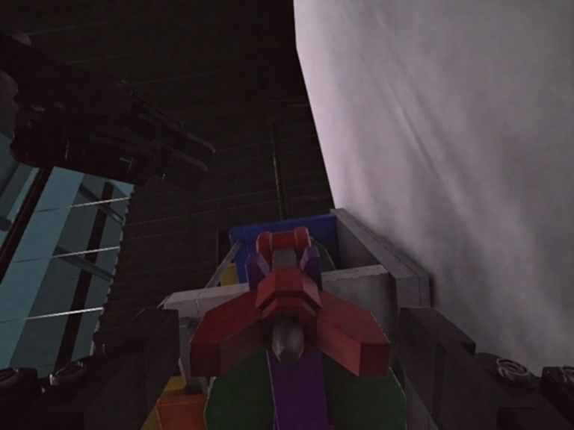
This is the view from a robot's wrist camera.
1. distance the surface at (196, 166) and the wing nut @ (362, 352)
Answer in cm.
12.7cm.
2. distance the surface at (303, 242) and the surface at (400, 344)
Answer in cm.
6.4cm.
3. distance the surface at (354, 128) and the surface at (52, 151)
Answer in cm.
20.5cm.
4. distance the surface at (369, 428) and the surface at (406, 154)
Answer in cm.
13.3cm.
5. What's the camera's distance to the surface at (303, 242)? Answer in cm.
13.2cm.
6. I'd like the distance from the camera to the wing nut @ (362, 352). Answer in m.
0.064m.
